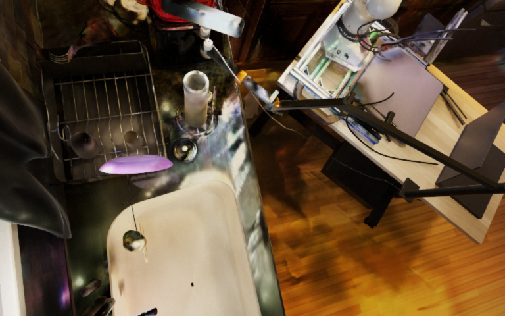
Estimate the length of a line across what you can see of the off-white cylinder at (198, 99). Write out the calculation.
Real size ≈ 6.1 cm
Edge pixels: (184, 99), (207, 99)
Size in the image = 207 − 184 = 23 px
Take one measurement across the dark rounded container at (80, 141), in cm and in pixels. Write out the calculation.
Real size ≈ 6.4 cm
Edge pixels: (76, 153), (93, 136)
Size in the image = √((93 − 76)² + (153 − 136)²) = 24 px
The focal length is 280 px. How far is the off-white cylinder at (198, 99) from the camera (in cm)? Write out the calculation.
Distance from the camera = focal length × real size ÷ size in the image = 280 × 6.1 ÷ 23 = 74.3 cm
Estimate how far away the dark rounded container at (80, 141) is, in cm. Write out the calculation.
Distance from the camera = focal length × real size ÷ size in the image = 280 × 6.4 ÷ 24 = 74.7 cm
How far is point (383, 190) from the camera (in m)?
1.89
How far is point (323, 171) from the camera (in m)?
1.88
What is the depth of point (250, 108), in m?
2.00
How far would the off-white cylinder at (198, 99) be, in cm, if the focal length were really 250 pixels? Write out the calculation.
Distance from the camera = focal length × real size ÷ size in the image = 250 × 6.1 ÷ 23 = 66.3 cm
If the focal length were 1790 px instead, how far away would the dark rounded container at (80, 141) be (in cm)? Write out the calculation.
Distance from the camera = focal length × real size ÷ size in the image = 1790 × 6.4 ÷ 24 = 477.3 cm
